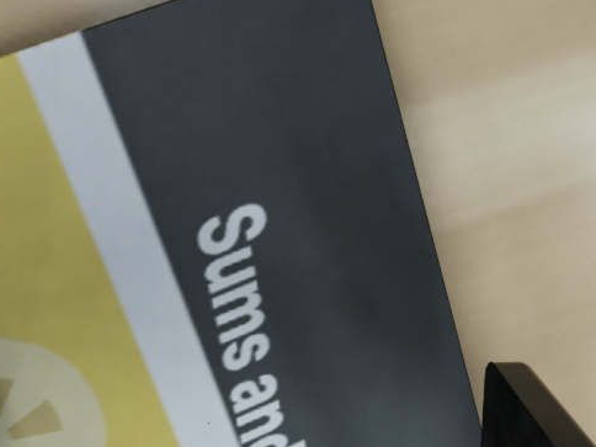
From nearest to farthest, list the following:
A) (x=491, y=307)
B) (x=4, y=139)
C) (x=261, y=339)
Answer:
(x=4, y=139) < (x=261, y=339) < (x=491, y=307)

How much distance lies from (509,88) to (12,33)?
0.093 m

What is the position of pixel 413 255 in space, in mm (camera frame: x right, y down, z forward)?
(21, 6, 130)

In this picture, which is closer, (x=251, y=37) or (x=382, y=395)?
(x=251, y=37)

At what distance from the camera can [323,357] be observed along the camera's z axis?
0.130 metres

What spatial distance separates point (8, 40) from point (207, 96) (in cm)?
3.5

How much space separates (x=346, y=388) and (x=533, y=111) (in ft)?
0.218

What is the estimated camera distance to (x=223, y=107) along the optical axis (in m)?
0.113

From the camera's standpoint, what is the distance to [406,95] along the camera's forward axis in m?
0.132

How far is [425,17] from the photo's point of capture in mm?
129

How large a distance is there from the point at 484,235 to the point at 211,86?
67 mm

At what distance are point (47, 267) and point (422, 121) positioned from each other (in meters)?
0.075

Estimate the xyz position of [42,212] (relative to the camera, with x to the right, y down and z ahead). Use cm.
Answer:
(-4.2, -0.2, 11.0)

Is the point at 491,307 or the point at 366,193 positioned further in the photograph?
the point at 491,307

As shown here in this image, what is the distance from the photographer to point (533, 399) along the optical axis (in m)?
0.103

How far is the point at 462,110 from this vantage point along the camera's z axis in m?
0.136

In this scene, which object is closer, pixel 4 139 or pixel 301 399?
pixel 4 139

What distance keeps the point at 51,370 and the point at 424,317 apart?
0.227ft

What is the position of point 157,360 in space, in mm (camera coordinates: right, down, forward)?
(-25, 24, 122)

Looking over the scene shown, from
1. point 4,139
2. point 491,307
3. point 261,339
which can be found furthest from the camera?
point 491,307

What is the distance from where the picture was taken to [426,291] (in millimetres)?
132

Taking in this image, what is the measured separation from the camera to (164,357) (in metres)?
0.122

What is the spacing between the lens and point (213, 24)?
0.359 ft
